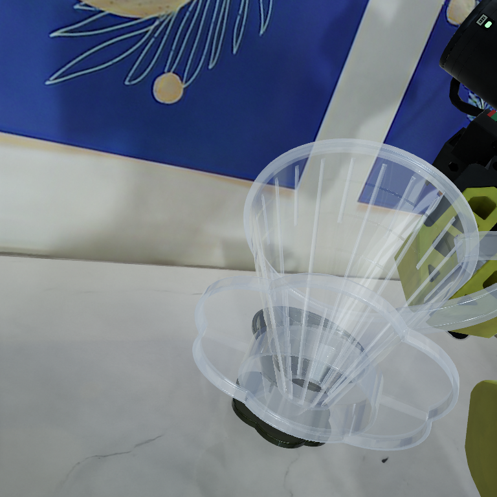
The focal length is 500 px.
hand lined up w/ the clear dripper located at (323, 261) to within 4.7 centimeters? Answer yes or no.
Yes.
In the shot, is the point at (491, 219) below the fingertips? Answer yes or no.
No.
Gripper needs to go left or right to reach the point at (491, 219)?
right
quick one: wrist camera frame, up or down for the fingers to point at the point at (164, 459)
down
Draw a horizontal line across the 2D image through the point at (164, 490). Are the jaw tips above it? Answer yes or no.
Yes.
